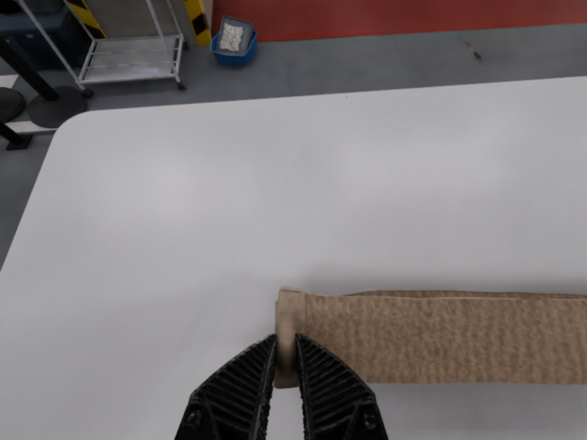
Operator: Compute the depth of the grey tray at [247, 36] in camera coordinates.
[A] 1.56 metres [B] 2.40 metres
Robot: [A]
Operator: Compute the depth of the rack at [157, 61] in camera coordinates.
[A] 1.48 metres [B] 0.70 metres
Robot: [A]
Operator: Compute the depth of the blue bin at [234, 58] in camera coordinates.
[A] 6.44 metres [B] 1.52 metres [C] 0.74 metres [D] 3.13 metres
Robot: [B]
Operator: Compute the depth of the post at [47, 112] in camera coordinates.
[A] 2.09 metres [B] 1.37 metres
Robot: [B]
Operator: Compute the depth of the spot at pixel [60, 170] in camera coordinates.
[A] 0.18 metres [B] 0.28 metres
Robot: [B]
Operator: Compute the depth of the spot at pixel [585, 326] in camera coordinates.
[A] 0.16 metres [B] 0.07 metres [C] 0.10 metres [D] 0.25 metres
Robot: [A]
Operator: What's the distance from my viewpoint to the spot at pixel [163, 40]?
[A] 1.80 metres [B] 1.27 metres [C] 0.91 metres
Robot: [B]
